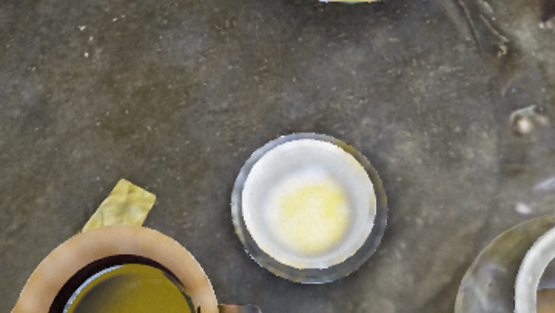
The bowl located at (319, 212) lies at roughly 0.535 meters from the camera.
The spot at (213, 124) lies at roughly 0.574 meters from the camera.
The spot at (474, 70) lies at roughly 0.584 meters from the camera.
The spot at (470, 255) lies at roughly 0.526 meters from the camera.
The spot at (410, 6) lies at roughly 0.611 meters from the camera.
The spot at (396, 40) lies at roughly 0.598 meters from the camera.
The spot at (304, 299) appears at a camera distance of 0.517 meters.
